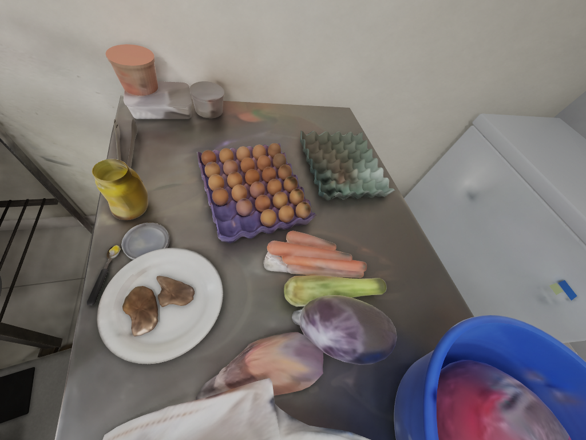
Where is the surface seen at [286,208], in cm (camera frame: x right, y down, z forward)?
(-1.7, -3.1, 62.7)

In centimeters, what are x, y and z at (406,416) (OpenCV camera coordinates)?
(20.1, 34.9, 42.9)

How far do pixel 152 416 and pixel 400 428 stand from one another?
434mm

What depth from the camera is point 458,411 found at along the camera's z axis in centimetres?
39.1

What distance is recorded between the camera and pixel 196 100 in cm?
82.0

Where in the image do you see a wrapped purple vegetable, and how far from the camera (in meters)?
(334, 334), 0.460 meters

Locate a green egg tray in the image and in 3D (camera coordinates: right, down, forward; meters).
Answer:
[346, 168], at (0.190, -0.182, 0.858)

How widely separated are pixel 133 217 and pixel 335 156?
25.66 inches

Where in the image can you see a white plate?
(190, 270)

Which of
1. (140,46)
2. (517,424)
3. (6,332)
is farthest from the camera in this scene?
(6,332)

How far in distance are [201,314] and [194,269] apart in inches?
4.09

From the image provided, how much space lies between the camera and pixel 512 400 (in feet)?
1.33

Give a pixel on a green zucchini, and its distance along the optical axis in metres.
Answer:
(331, 285), 0.550 metres

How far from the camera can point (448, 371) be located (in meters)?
0.46

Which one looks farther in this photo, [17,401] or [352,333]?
[17,401]

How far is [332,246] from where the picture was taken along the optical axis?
623mm

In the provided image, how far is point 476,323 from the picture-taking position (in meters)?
0.43

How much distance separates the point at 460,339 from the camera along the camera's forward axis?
19.20 inches

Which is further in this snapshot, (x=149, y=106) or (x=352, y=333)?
(x=149, y=106)

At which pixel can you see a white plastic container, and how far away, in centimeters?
[165, 107], 78.7 centimeters

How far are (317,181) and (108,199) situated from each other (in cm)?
54.5

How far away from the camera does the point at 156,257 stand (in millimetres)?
549
